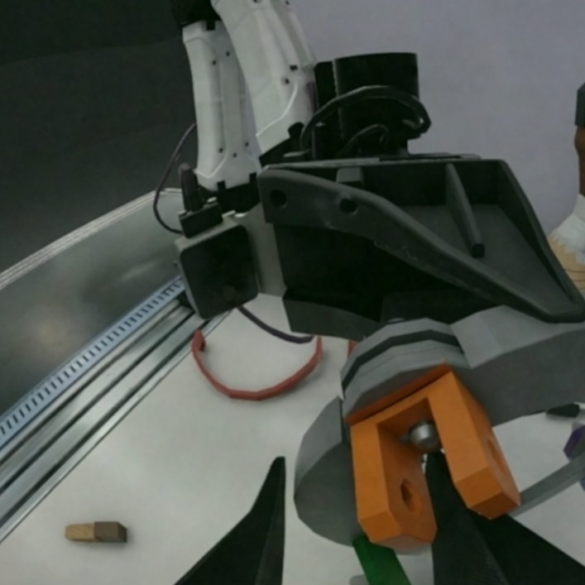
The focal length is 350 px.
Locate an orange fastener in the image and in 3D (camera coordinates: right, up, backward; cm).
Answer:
(395, 511), at (1.8, -4.1, -5.4)

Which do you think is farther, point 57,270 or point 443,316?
point 57,270

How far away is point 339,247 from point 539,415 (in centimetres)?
27.1

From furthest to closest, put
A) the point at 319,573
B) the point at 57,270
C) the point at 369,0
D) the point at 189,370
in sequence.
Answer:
the point at 57,270 > the point at 369,0 > the point at 189,370 > the point at 319,573

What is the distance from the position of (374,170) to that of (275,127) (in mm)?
160

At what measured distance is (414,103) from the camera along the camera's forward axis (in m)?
0.154

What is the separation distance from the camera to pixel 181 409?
1.058 ft

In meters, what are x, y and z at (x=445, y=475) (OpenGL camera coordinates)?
(0.044, -0.057, -0.089)

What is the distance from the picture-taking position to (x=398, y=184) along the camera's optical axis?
0.411ft

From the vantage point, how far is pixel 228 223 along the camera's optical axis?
0.177 metres

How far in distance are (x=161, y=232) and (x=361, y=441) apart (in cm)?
67.8

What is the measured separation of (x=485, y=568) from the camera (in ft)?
0.182

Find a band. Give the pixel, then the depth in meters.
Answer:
(201, 341), 0.382 meters

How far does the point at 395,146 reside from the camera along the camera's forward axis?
22.6 centimetres

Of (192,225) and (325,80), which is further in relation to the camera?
(325,80)

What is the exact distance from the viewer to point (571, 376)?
68mm

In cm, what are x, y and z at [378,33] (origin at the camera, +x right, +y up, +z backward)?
(14.7, 45.2, -47.8)

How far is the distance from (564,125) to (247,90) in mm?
643

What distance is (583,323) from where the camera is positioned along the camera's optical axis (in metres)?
0.061
